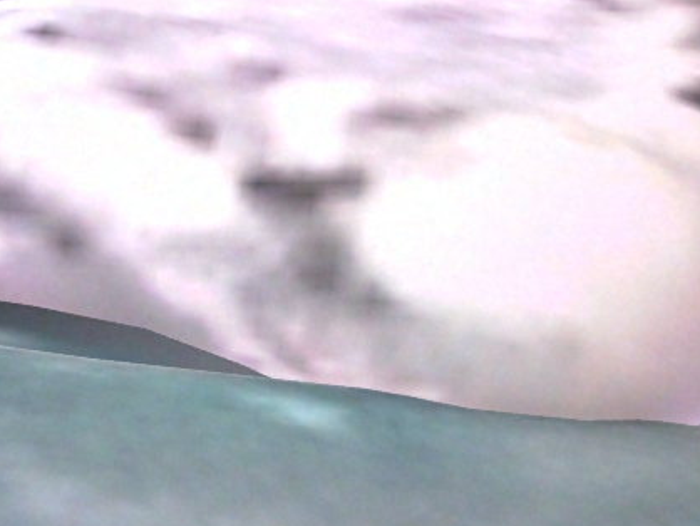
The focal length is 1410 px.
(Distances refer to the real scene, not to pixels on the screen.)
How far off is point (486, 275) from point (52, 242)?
0.300 ft

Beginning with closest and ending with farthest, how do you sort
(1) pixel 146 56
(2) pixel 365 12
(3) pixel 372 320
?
(3) pixel 372 320 < (1) pixel 146 56 < (2) pixel 365 12

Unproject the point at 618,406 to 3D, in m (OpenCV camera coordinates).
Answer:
(0.055, 0.029, 0.295)

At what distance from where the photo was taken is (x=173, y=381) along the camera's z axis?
27.4 centimetres

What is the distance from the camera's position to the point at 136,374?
274 mm

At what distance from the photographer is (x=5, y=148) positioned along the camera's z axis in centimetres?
30.1

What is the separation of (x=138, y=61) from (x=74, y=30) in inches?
0.67

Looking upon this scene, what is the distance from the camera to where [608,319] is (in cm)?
29.3

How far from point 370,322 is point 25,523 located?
0.303 ft

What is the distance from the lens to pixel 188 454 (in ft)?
0.81

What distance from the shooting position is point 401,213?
29.6 centimetres

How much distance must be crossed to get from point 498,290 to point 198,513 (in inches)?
3.40

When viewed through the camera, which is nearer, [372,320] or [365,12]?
[372,320]

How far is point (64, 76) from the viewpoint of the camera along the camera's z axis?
31.2cm

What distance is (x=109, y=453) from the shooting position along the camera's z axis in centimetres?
24.1

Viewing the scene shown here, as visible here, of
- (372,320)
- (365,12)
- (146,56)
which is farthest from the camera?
(365,12)

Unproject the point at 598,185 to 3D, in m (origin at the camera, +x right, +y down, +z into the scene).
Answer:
(0.054, -0.017, 0.310)

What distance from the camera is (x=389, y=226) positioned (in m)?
0.29

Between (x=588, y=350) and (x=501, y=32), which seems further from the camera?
(x=501, y=32)

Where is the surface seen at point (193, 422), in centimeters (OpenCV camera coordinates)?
(-2.9, 2.9, 25.7)

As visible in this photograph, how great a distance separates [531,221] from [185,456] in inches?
3.69

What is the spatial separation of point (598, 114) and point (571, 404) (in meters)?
0.08

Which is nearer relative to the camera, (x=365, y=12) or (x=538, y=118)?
(x=538, y=118)
